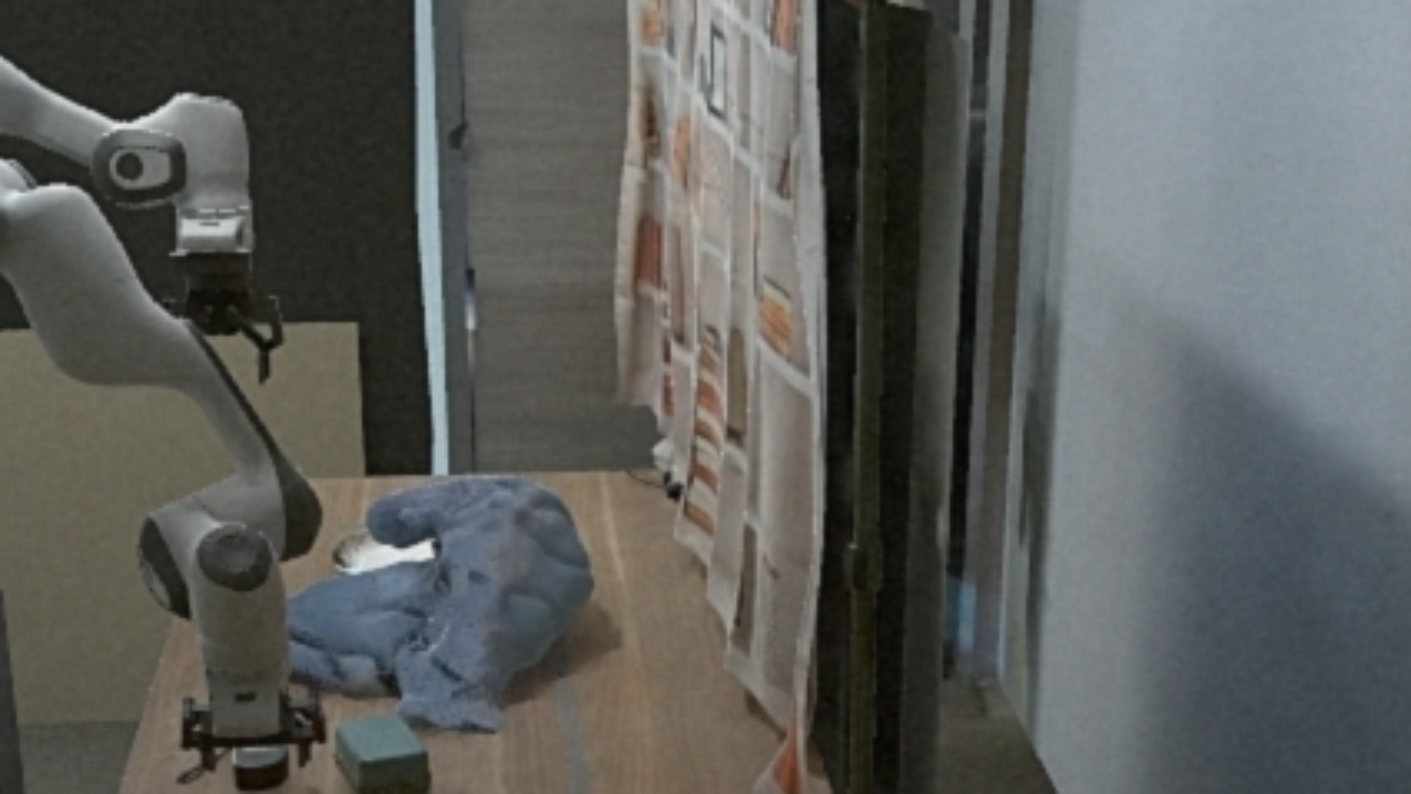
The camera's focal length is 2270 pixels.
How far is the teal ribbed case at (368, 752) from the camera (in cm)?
243.2
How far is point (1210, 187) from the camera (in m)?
3.29
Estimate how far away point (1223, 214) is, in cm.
323.1
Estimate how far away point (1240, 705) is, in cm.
321.6
